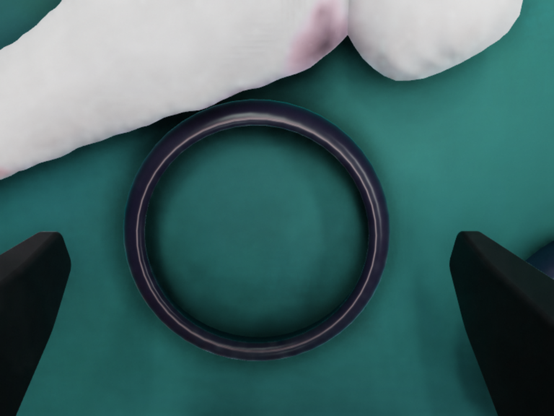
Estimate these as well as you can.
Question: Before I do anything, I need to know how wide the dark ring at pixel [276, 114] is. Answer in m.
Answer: 0.077 meters

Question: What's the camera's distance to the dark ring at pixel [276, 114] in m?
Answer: 0.123 meters

